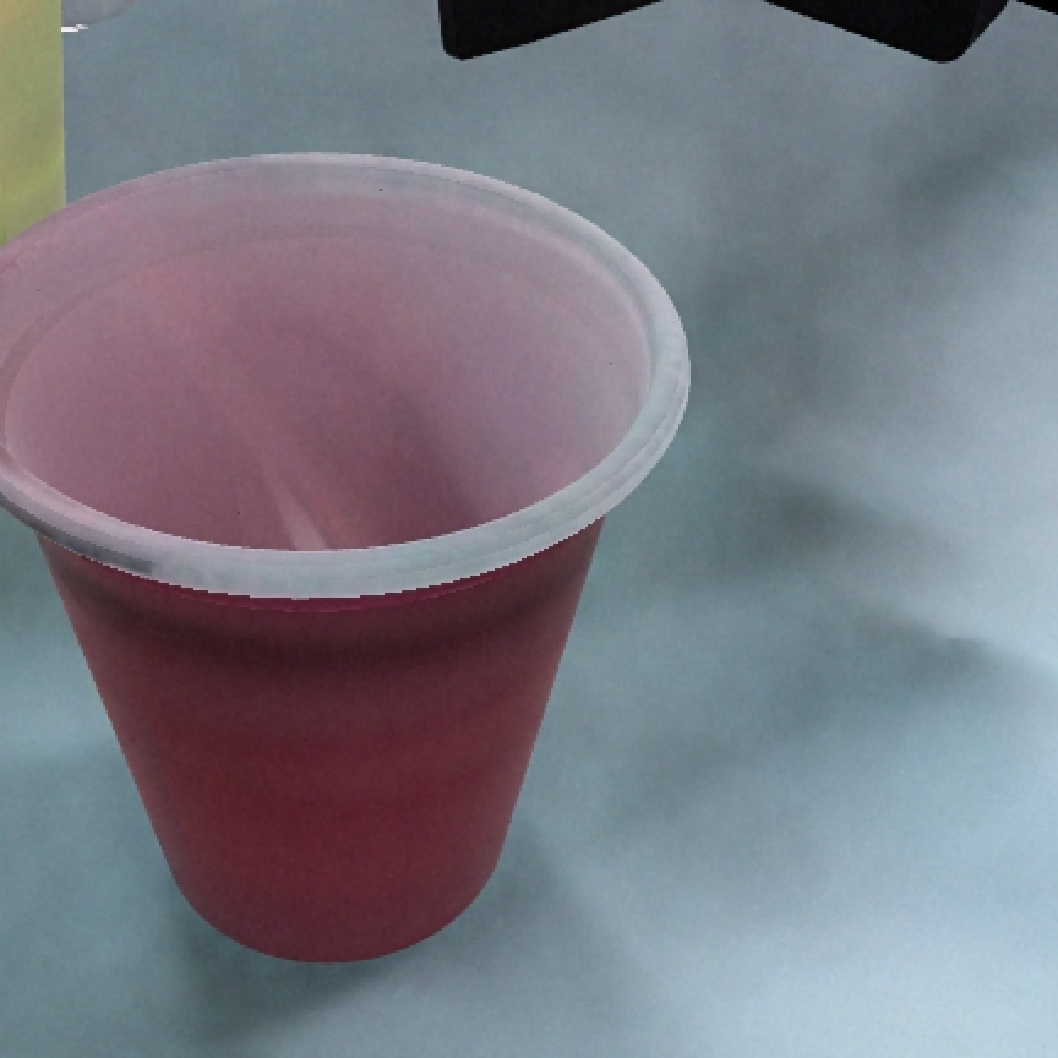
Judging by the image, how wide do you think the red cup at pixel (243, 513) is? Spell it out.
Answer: Sixty-eight millimetres.
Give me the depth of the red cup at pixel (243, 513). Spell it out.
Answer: One hundred eighty-nine millimetres.
